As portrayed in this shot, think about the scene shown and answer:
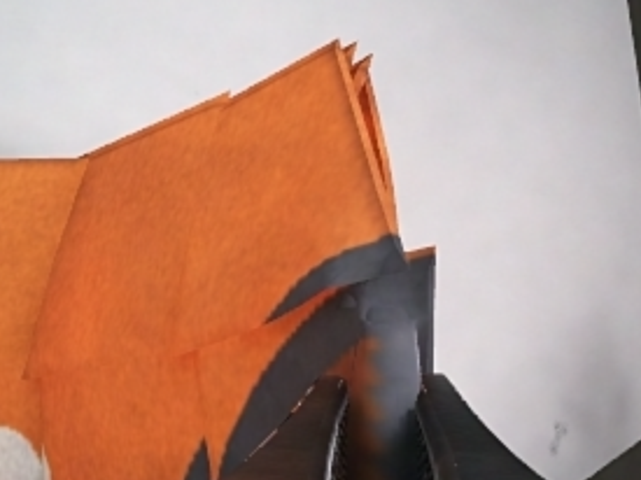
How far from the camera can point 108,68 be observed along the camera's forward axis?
321 millimetres

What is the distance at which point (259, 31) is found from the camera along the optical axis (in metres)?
0.369

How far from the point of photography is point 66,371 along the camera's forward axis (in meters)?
0.213

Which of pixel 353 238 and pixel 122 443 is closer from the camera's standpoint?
pixel 353 238

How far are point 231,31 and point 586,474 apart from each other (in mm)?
434

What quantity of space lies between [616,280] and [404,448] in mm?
523

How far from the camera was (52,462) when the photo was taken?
217 millimetres

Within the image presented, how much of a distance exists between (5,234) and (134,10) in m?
0.139

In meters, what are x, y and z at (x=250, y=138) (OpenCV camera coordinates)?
(-0.020, -0.030, 0.194)

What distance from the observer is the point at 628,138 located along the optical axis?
0.588 meters

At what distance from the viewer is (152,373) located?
187 mm

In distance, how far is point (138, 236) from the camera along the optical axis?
212mm

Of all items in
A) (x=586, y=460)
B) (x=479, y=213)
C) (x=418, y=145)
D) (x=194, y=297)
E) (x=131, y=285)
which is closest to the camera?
(x=194, y=297)

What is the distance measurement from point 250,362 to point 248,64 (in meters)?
0.239

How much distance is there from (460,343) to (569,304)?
13.6 centimetres

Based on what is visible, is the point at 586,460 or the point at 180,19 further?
the point at 586,460

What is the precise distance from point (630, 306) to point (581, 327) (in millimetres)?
84

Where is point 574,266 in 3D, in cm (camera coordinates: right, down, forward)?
(21.6, 2.3, 52.0)

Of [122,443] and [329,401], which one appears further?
[122,443]

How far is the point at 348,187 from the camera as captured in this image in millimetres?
156

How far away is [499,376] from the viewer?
1.493ft

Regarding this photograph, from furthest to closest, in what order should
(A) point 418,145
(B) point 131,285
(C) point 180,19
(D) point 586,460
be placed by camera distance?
(D) point 586,460 → (A) point 418,145 → (C) point 180,19 → (B) point 131,285

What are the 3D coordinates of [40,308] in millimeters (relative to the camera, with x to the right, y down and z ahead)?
(-95, 24, 235)
